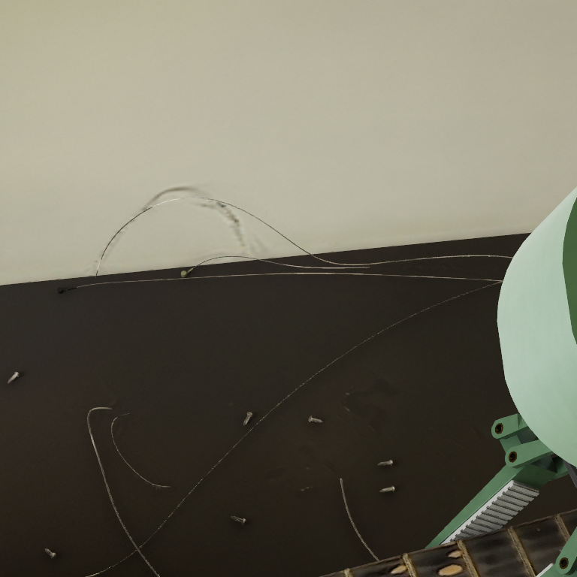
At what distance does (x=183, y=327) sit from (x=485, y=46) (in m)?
0.27

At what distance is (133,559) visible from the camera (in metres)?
1.11

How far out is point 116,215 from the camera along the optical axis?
1.23 meters

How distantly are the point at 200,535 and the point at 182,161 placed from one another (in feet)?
0.81

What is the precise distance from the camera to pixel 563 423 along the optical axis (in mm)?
252

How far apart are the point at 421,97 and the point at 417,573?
34.5 cm

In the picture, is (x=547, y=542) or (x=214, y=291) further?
(x=214, y=291)

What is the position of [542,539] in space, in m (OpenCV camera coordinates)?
(0.137, 0.136, 1.004)

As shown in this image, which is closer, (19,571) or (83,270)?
(19,571)

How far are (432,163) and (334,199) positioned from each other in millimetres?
70

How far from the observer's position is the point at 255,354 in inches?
48.06

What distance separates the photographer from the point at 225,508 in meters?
1.14

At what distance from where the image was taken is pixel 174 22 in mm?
1124

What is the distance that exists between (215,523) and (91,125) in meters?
0.26

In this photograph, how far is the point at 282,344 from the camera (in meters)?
1.23

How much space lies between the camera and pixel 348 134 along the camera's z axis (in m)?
1.21

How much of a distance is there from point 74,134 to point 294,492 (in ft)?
0.87

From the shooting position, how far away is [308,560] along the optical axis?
3.640 feet

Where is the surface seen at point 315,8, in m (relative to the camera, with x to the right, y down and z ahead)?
(0.017, -0.171, 1.132)

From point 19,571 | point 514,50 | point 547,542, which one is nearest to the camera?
point 547,542

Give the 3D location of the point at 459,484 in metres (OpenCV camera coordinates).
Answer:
(0.106, 0.121, 1.150)

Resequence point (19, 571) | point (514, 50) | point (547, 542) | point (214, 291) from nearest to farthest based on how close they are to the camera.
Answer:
point (547, 542), point (19, 571), point (514, 50), point (214, 291)
